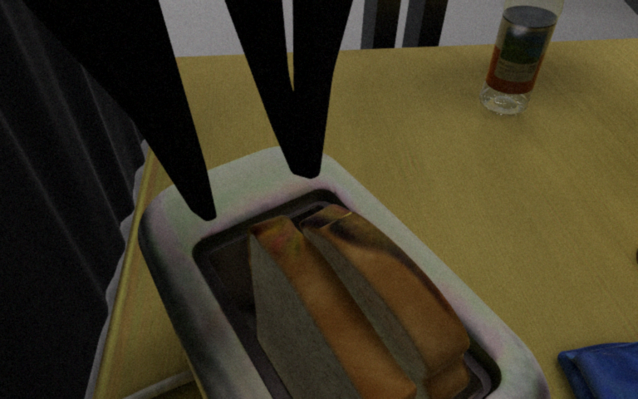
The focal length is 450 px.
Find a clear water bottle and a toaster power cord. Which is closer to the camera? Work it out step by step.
Clear water bottle: pixel (514, 81), depth: about 56.5 cm
Toaster power cord: pixel (152, 393), depth: about 32.9 cm
Comparison: 32.9 < 56.5
Answer: toaster power cord
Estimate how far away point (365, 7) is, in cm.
88.5
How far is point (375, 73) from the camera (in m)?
0.679
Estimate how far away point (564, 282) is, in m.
0.416
